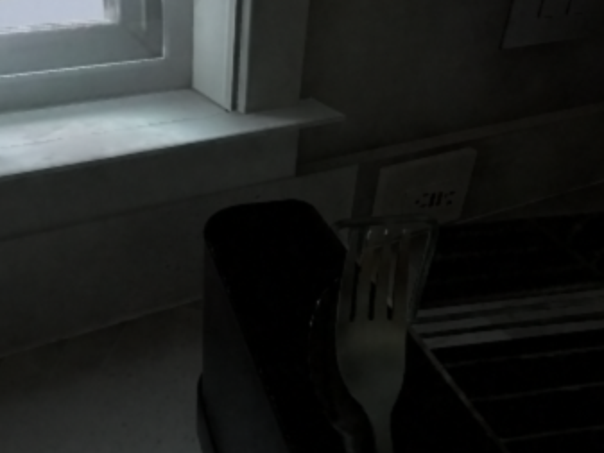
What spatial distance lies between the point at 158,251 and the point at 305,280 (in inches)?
7.87

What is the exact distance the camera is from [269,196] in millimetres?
513

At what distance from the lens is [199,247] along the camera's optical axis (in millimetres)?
494

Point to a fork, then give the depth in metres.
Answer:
(379, 366), 0.210 metres

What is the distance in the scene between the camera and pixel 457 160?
61.8 centimetres

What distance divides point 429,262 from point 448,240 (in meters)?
0.018

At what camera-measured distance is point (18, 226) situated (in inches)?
15.15

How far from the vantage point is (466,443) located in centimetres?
19.8

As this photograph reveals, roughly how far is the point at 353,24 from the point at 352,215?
182mm

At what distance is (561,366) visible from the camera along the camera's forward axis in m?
0.438

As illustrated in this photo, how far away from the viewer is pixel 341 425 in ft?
0.691

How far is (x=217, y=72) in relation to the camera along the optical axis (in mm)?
461

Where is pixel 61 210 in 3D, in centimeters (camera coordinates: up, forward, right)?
(1.2, 39.9, -17.9)

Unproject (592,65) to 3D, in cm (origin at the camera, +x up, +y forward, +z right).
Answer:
(18.9, 73.7, 31.8)
